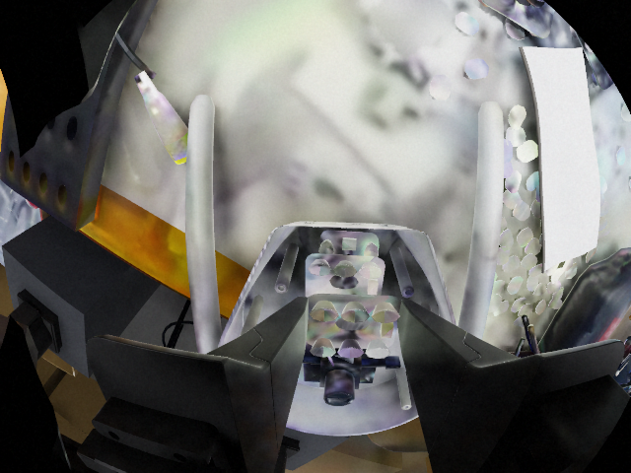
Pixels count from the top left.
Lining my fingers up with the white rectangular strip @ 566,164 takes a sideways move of 13 centimetres right.
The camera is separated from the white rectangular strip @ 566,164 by 13 centimetres.
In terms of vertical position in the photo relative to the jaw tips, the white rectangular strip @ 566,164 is further up.
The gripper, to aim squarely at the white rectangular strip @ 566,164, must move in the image up.
